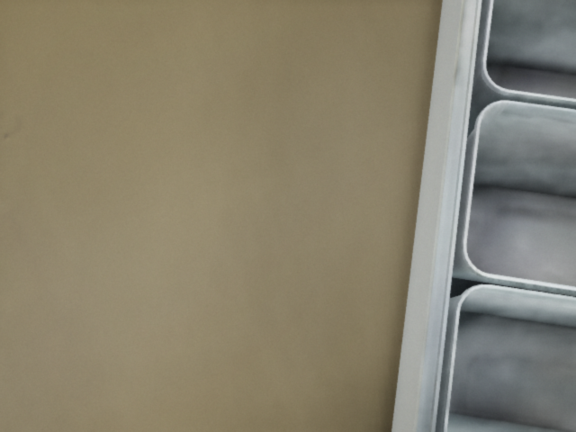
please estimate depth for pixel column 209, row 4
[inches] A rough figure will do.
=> 12 in, roughly.
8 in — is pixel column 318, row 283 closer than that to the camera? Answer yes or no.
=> no
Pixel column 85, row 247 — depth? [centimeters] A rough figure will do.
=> I'd estimate 29 cm.
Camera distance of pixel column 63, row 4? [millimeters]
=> The camera is 310 mm from pixel column 63, row 4.
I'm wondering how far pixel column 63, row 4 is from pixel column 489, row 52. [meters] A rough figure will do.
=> roughly 0.21 m
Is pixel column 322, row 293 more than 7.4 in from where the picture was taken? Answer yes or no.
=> yes
